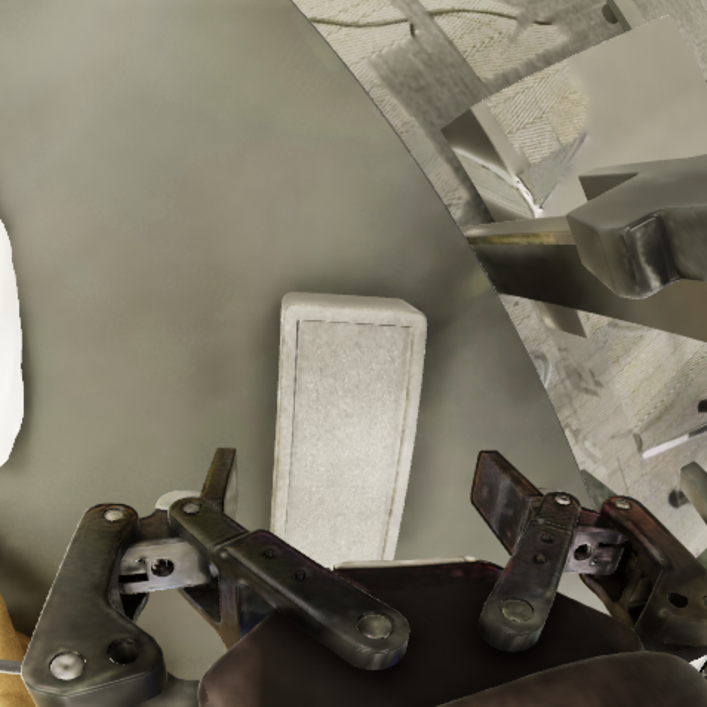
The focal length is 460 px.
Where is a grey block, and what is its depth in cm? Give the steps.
Pixel: (378, 350)
Edge pixels: (275, 428), (414, 437)
Span in pixels = √((414 - 275)² + (437 - 428)²) = 139 px
Actual span ≈ 5.0 cm
Depth = focal length · actual span / span in pixels = 460 · 5.0 / 139 = 16.5 cm
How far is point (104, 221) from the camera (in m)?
0.17
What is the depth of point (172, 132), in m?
0.16
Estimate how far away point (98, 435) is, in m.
0.19
